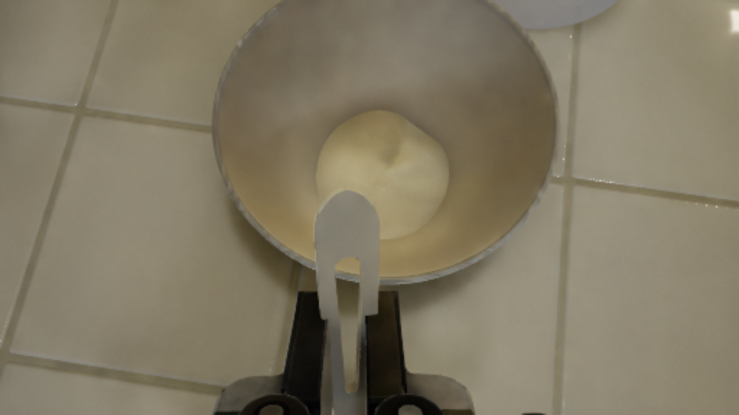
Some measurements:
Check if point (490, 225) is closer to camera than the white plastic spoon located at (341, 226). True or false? False.
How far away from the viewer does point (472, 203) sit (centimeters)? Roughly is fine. 29
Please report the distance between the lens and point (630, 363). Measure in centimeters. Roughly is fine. 29
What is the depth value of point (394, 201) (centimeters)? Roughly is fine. 30
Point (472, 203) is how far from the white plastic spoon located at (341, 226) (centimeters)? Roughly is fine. 16
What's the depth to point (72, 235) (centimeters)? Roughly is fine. 30
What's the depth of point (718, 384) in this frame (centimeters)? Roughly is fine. 29
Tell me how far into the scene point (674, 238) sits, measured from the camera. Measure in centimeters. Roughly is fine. 31
